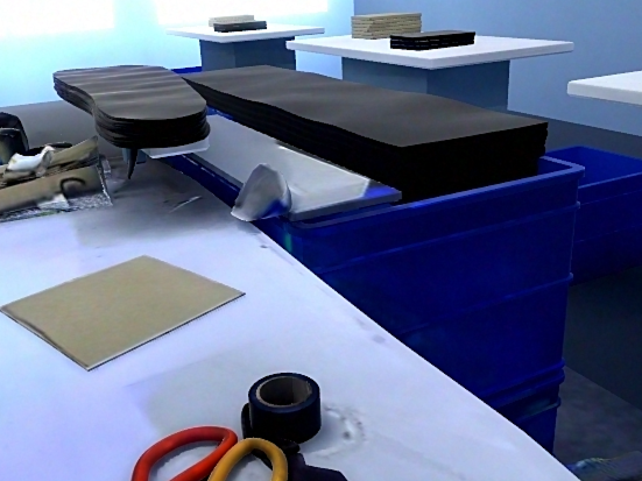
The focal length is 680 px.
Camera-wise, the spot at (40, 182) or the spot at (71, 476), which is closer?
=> spot at (71, 476)
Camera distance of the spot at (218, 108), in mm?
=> 1789
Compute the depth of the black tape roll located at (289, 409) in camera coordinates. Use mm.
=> 506
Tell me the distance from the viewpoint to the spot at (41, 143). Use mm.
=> 1751
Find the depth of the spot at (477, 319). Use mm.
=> 1151
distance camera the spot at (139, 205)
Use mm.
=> 1090
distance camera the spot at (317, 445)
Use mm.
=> 513
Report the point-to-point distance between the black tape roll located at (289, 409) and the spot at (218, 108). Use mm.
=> 1389
